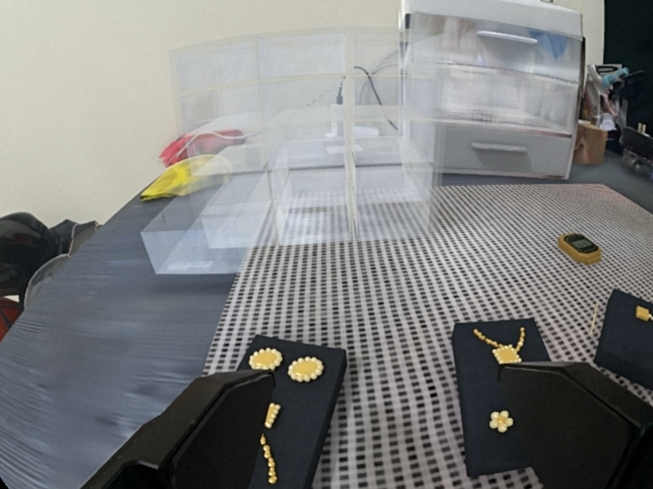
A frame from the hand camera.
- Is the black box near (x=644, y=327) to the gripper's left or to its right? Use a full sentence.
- Relative to the end effector, the black box near (x=644, y=327) falls on the right.
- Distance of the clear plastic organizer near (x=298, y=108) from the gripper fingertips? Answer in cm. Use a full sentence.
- From the end effector fingertips to the clear plastic organizer near (x=298, y=108) it is 16.4 centimetres.
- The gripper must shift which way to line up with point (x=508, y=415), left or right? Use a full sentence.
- To center on point (x=508, y=415), the arm must translate right.
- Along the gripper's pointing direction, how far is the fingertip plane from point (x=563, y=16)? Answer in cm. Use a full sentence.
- The axial distance from the jaws to point (x=563, y=16) is 20.2 centimetres.
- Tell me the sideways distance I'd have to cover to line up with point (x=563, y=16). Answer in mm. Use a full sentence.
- Laterally, point (x=563, y=16) lies away from the gripper tips by 238 millimetres to the right.
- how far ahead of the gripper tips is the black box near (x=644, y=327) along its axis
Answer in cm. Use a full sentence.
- In the gripper's forward direction, the gap from the tips to the black box near (x=644, y=327) measures 4.2 centimetres.
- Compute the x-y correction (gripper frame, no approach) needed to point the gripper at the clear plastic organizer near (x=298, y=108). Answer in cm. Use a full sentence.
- The in-plane displacement from the gripper axis to the clear plastic organizer near (x=298, y=108) amounts to 5.1 centimetres to the left and 11.3 centimetres up.
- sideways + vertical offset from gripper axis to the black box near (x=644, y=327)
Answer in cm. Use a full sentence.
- To center the black box near (x=644, y=327) on the tool axis, the gripper moves 15.3 centimetres to the right and 1.8 centimetres down.
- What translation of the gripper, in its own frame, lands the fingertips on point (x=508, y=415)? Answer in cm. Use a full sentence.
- The hand-frame displacement from the fingertips to point (x=508, y=415) is 4.8 centimetres to the right, 3.2 centimetres down and 1.6 centimetres forward.
